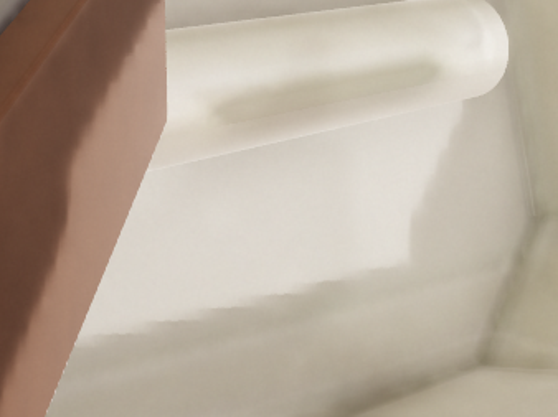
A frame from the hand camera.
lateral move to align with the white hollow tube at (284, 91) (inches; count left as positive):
+0.8
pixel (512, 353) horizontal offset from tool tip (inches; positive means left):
-1.2
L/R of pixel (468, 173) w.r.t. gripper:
right
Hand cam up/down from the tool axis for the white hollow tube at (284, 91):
down
